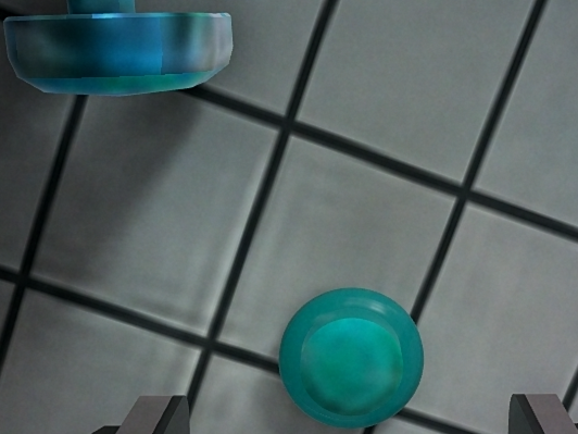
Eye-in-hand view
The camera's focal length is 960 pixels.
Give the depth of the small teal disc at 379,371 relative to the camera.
18.9 cm.

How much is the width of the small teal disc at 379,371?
2.9 cm.

